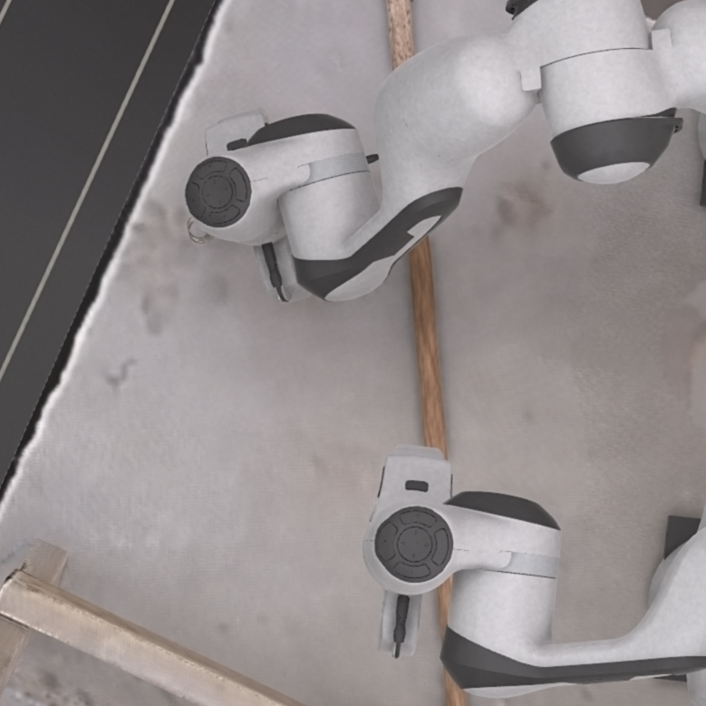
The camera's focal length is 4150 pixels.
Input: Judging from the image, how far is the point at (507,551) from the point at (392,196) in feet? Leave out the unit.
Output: 1.2
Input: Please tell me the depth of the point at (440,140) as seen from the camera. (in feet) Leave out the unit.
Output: 12.5
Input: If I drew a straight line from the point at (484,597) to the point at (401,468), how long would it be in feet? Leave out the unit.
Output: 0.6
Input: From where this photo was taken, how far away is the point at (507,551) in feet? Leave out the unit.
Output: 12.3
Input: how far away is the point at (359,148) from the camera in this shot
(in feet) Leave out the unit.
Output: 13.3
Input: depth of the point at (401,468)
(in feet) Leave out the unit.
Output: 12.7
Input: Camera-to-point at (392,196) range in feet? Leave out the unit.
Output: 12.8
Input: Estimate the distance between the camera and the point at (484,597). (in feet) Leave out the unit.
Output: 12.3
